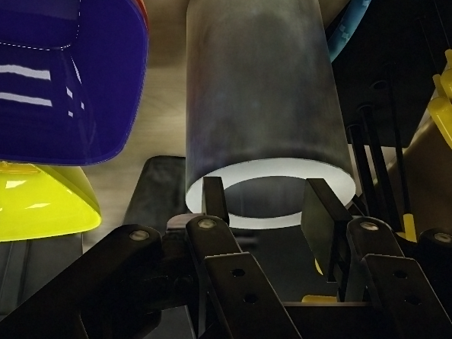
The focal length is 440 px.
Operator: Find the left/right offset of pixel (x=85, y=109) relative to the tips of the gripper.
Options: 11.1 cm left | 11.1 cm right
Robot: 11.1 cm left
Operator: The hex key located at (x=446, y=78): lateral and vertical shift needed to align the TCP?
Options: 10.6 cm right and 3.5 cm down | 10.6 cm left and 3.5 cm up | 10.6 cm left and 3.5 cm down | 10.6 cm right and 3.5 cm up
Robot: 10.6 cm right and 3.5 cm up
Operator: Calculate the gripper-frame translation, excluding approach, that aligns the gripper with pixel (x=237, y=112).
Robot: 0.2 cm left and 1.5 cm up
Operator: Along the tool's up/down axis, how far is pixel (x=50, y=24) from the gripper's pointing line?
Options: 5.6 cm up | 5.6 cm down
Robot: 5.6 cm up
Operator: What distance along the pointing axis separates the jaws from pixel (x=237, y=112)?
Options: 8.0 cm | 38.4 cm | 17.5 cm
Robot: 8.0 cm
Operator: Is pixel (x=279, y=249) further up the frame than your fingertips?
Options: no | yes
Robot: no
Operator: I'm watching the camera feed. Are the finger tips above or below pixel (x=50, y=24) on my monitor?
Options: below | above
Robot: below
